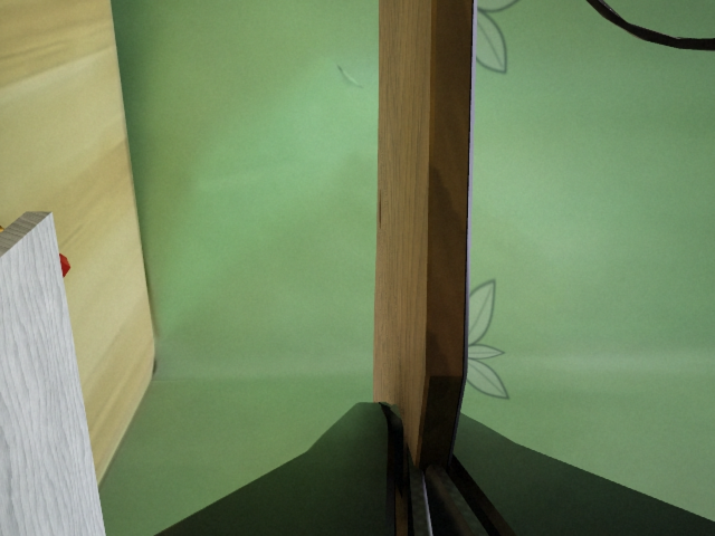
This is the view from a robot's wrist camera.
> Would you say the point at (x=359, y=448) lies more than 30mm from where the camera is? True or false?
true
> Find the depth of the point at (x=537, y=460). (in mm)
65mm or so.
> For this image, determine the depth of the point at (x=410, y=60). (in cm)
I'd estimate 6.9cm.
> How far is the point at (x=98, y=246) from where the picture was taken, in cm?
I'd estimate 62.7cm.
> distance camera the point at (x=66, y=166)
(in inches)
The camera is 21.9in from the point at (x=66, y=166).
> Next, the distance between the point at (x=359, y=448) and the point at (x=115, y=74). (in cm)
Around 66.0cm, point to point.
